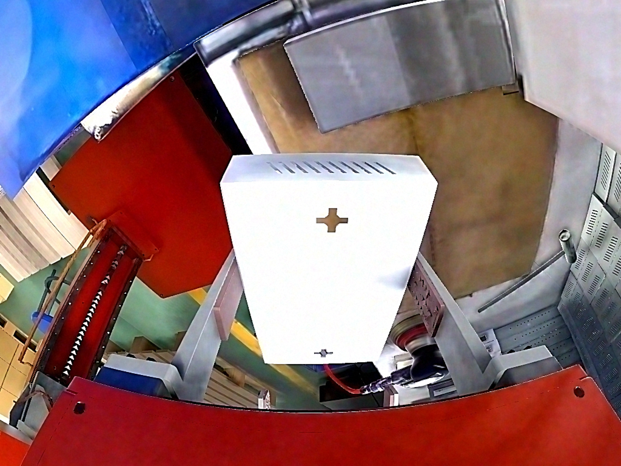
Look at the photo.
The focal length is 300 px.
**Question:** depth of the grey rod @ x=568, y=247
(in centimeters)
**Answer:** ~33.3 centimeters

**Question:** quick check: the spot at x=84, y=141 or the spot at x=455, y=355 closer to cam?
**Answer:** the spot at x=455, y=355

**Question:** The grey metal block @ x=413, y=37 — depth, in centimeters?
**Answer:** ~16.5 centimeters

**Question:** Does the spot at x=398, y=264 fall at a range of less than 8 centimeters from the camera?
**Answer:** no

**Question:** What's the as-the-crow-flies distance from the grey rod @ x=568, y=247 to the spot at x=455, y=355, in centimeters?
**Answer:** ~41.1 centimeters

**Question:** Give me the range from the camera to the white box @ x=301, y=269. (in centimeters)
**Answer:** ~14.9 centimeters

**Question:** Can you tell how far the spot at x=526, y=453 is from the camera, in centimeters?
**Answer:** ~4.3 centimeters

